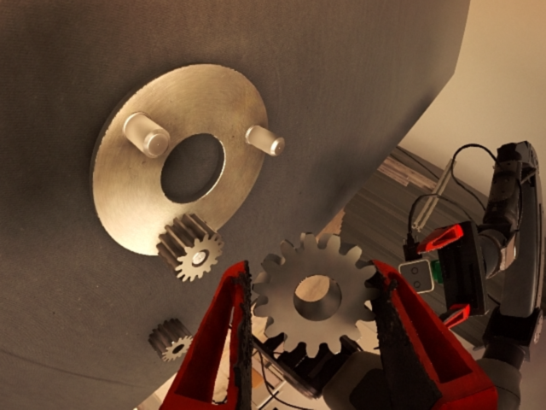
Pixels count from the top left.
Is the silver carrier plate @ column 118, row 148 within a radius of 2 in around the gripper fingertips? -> No
